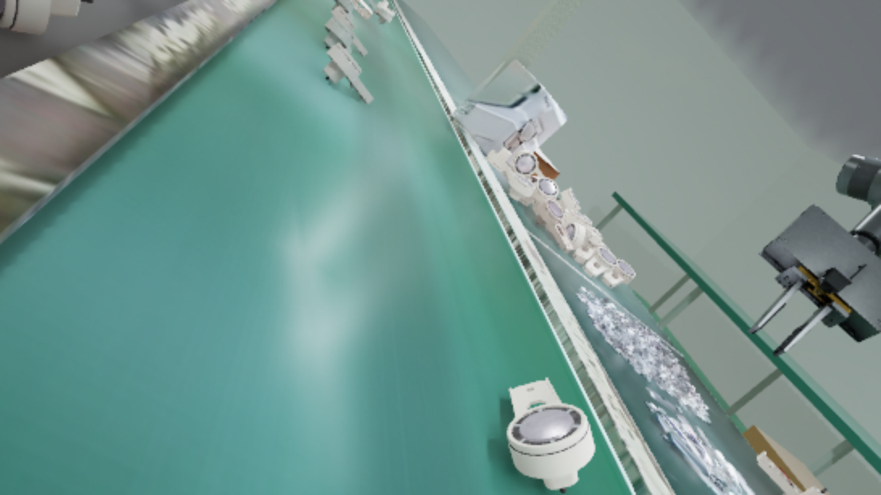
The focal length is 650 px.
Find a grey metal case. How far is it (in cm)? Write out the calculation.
Pixel: (517, 107)
Opposite edges: (478, 145), (541, 85)
Size in the image = √((541 - 478)² + (145 - 85)²) = 87 px
Real size ≈ 15.7 cm
Distance = focal length · real size / size in the image = 650 · 15.7 / 87 = 117.3 cm
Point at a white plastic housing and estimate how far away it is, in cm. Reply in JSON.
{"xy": [549, 215], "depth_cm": 105.4}
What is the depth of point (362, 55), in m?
1.152
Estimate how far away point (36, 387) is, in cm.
18.4
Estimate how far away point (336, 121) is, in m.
0.660
